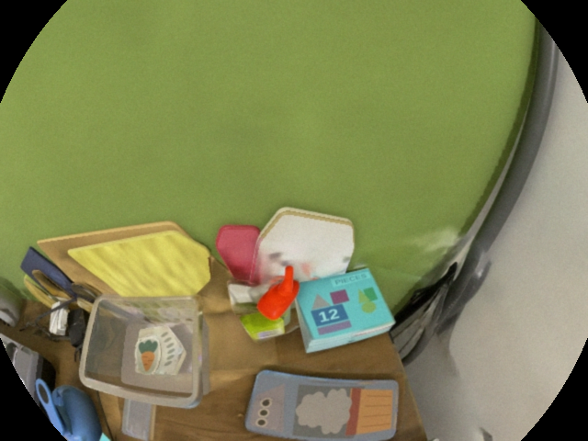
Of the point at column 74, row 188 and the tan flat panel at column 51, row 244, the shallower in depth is the point at column 74, row 188.
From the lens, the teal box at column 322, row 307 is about 204 millimetres away.
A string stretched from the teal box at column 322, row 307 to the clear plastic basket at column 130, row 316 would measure 254 millimetres.
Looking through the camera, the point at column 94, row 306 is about 178 millimetres away.
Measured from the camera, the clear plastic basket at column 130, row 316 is 215 millimetres away.
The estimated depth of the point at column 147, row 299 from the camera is 200 millimetres.
